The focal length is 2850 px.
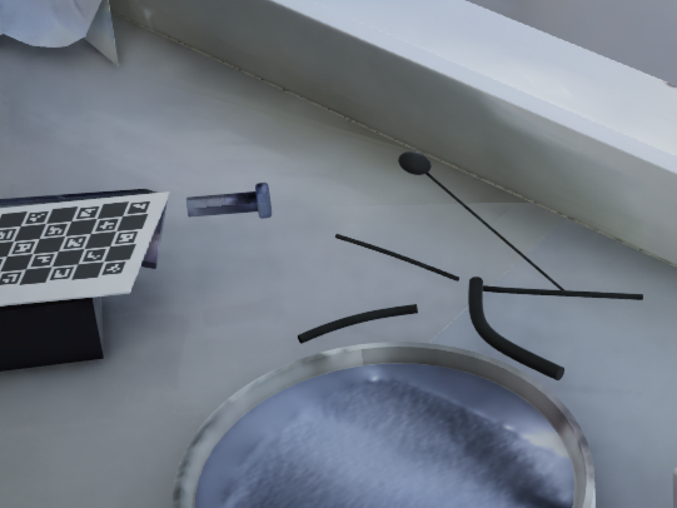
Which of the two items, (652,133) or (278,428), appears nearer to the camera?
(278,428)

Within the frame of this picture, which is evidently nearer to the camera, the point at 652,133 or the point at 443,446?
the point at 443,446

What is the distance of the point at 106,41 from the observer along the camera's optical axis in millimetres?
2754

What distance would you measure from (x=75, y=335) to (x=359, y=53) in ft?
1.27

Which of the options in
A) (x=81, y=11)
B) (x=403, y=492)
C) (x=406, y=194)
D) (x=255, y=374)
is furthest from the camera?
(x=81, y=11)

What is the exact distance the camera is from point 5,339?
2410 millimetres

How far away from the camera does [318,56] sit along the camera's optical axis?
103.52 inches

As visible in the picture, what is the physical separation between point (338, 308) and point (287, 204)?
151 millimetres

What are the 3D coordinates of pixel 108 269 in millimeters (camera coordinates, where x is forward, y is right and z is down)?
(2403, -194, 13)

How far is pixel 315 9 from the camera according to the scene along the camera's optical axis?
102.82 inches

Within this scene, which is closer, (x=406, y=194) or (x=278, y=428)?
(x=278, y=428)

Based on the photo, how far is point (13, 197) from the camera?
261.1cm

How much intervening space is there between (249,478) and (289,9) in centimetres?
54.5

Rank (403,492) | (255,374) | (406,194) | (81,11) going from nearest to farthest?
(403,492) → (255,374) → (406,194) → (81,11)

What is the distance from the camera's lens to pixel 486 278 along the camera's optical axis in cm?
247.1

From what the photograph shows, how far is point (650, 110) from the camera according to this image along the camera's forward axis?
8.080ft

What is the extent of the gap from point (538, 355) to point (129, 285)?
1.151 ft

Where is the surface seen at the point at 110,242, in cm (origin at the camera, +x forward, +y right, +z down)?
(242.9, -19.4, -1.0)

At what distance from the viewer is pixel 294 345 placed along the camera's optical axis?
242.7 centimetres

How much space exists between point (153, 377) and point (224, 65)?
17.02 inches

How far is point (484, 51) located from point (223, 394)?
1.335 ft

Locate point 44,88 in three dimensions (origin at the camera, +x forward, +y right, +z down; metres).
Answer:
(2.732, -0.282, -0.159)

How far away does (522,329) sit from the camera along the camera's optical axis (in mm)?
2418
